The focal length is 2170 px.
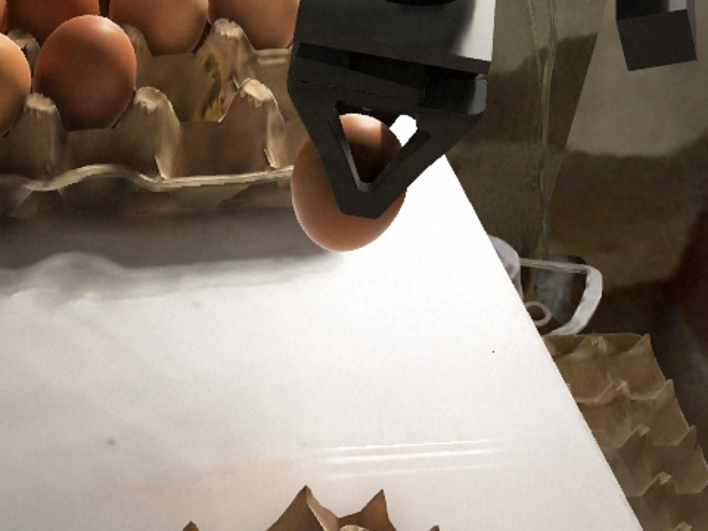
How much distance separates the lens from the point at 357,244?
81.3 cm

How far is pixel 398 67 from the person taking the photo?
73.3cm

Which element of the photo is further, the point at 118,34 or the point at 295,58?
the point at 118,34

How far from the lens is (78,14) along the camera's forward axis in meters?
0.953

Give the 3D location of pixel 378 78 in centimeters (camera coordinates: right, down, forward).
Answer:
(0.8, -6.2, 72.4)

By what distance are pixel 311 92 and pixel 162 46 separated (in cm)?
25.4

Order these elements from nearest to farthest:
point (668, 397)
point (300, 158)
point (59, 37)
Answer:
point (300, 158), point (59, 37), point (668, 397)

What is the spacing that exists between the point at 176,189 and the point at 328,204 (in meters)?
0.141

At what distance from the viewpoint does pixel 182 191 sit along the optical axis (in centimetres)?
93.4

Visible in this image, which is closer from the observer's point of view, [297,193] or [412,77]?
[412,77]

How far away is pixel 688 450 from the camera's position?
1.610 metres

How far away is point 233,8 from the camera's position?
0.978 meters

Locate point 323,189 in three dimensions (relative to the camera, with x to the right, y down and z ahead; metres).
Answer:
(-0.011, -0.028, 0.794)

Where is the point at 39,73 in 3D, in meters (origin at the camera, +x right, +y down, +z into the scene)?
(-0.135, -0.082, 0.927)

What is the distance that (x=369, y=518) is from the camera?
828 millimetres

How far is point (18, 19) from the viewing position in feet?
3.124

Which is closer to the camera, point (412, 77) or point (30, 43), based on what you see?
point (412, 77)

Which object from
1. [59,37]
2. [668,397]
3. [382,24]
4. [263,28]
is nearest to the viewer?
[382,24]

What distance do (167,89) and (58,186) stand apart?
9.0 centimetres

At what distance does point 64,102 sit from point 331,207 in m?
0.178

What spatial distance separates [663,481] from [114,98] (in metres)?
0.748

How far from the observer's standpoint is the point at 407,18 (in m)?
0.717

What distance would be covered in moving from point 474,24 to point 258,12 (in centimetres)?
27.3
